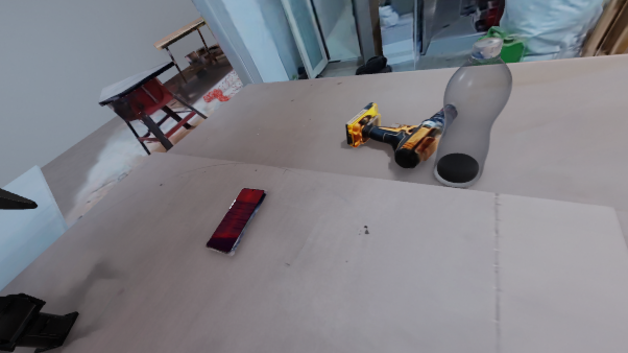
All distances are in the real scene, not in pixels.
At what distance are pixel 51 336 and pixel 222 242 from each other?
38.2cm

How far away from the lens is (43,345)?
0.434m

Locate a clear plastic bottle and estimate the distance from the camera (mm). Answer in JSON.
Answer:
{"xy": [460, 149], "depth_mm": 352}

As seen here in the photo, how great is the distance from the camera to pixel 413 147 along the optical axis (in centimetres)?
44.3

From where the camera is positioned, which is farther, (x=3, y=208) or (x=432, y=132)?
(x=432, y=132)

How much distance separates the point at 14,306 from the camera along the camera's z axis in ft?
1.294

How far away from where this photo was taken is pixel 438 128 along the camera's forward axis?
0.461 m

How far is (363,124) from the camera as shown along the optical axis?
0.537m

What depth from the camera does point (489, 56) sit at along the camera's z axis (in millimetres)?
264

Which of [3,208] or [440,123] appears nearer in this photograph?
[3,208]

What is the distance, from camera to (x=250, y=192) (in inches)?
21.45

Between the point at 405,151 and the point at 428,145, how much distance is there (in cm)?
5.2

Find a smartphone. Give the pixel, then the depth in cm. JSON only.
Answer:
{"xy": [238, 220], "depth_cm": 49.5}

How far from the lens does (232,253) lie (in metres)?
0.446

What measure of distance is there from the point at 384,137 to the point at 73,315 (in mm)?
809

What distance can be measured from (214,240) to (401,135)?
0.486 metres

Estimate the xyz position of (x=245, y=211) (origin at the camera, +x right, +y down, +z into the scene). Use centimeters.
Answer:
(-16.2, 8.4, 50.7)

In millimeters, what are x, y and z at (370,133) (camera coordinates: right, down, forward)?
(142, -107, 536)

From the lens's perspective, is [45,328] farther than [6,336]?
Yes
